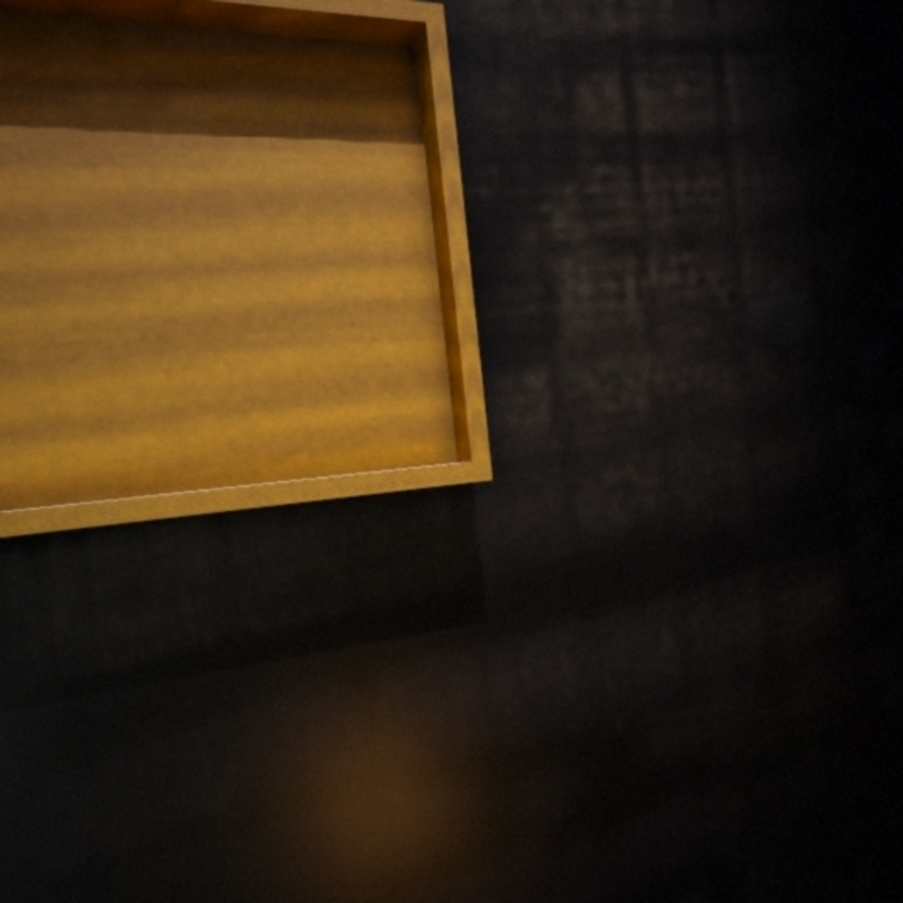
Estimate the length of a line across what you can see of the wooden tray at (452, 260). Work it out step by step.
True size ≈ 17.4 cm
Edges: (428, 22), (474, 462)
Apparent size = sqrt((474 - 428)^2 + (462 - 22)^2) = 442 px
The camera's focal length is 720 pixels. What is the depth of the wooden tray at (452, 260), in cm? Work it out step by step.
Depth = focal length * true size / apparent size = 720 * 17.4 / 442 = 28.3 cm
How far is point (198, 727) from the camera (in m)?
0.271
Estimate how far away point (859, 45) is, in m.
0.390
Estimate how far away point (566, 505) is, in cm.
32.3
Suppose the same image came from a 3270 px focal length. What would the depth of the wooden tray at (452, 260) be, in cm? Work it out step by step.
Depth = focal length * true size / apparent size = 3270 * 17.4 / 442 = 128.7 cm
